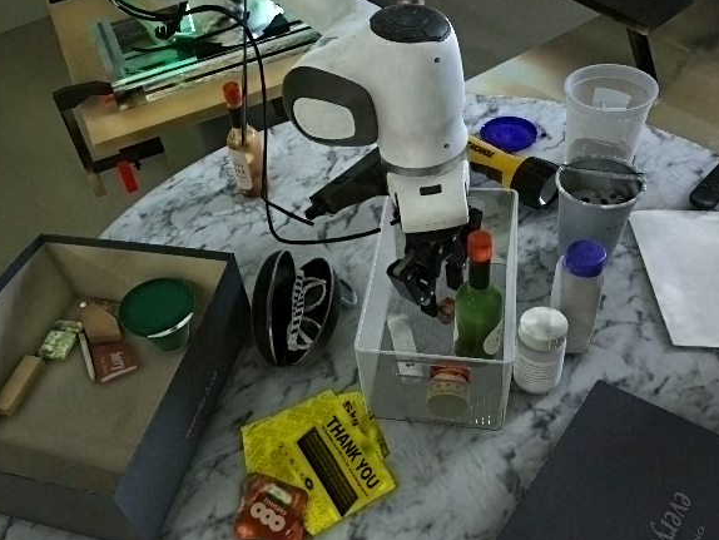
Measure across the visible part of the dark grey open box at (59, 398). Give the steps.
Physical size ≈ 33.3 cm
Edge pixels: (8, 516), (128, 242)
Size in the image = √((128 - 8)² + (516 - 242)²) = 299 px
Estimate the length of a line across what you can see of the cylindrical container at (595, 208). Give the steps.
Physical size ≈ 8.2 cm
Edge pixels: (558, 200), (630, 216)
Size in the image = √((630 - 558)² + (216 - 200)²) = 74 px
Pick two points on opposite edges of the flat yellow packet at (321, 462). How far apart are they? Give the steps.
Physical size ≈ 11.8 cm
Edge pixels: (280, 480), (383, 436)
Size in the image = √((383 - 280)² + (480 - 436)²) = 112 px
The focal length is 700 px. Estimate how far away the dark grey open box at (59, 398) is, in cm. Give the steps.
Distance = focal length · physical size / size in the image = 700 · 33.3 / 299 = 78.0 cm
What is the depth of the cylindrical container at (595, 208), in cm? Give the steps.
Distance = focal length · physical size / size in the image = 700 · 8.2 / 74 = 77.6 cm
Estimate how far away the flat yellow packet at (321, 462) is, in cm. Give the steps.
Distance = focal length · physical size / size in the image = 700 · 11.8 / 112 = 73.8 cm
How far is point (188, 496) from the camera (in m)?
0.734
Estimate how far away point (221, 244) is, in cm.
100.1
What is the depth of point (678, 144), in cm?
103.0
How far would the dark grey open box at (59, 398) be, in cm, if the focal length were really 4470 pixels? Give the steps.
Distance = focal length · physical size / size in the image = 4470 · 33.3 / 299 = 497.8 cm
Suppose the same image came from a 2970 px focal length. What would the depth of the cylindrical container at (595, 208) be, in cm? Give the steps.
Distance = focal length · physical size / size in the image = 2970 · 8.2 / 74 = 329.1 cm
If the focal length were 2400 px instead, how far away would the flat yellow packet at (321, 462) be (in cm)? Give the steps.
Distance = focal length · physical size / size in the image = 2400 · 11.8 / 112 = 252.9 cm
